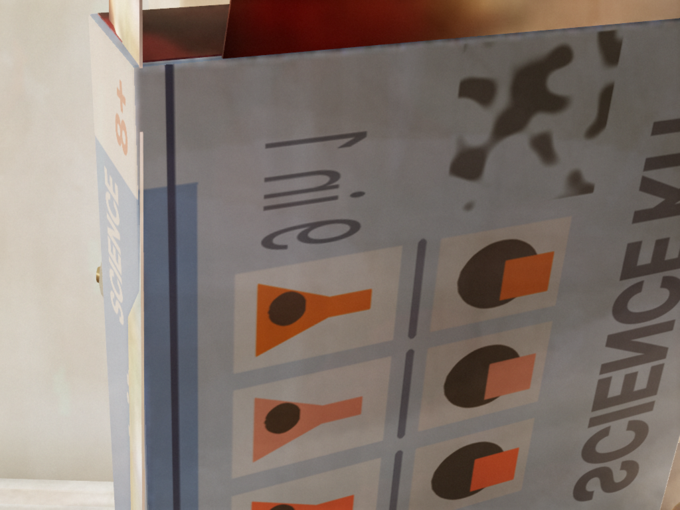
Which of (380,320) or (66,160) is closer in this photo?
(380,320)

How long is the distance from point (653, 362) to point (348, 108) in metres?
0.154

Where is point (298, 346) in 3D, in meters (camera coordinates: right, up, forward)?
(-0.011, -0.024, 0.282)

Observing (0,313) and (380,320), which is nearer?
(380,320)

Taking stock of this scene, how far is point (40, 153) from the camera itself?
1134 mm

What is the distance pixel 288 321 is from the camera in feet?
0.908

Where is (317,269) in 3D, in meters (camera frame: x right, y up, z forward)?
(-0.006, -0.004, 0.273)

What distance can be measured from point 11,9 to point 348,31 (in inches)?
35.34

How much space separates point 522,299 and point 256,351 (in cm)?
8.2

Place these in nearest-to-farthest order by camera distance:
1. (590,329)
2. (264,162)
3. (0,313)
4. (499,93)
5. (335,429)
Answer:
(264,162), (499,93), (335,429), (590,329), (0,313)

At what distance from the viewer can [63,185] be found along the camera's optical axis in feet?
3.782

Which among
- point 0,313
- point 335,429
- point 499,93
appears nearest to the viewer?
point 499,93

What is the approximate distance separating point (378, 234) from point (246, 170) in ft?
0.142

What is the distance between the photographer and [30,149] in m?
1.132

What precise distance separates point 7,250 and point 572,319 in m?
0.970

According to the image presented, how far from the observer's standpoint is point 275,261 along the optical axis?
266 mm

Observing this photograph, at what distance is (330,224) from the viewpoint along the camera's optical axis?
10.56 inches

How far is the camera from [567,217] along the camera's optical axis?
0.991 feet

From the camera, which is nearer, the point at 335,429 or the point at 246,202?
the point at 246,202

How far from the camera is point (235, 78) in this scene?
23.8 centimetres

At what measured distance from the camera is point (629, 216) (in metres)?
0.313

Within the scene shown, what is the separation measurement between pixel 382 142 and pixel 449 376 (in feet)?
0.269

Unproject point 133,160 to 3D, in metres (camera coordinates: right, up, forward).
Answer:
(-0.046, 0.021, 0.239)
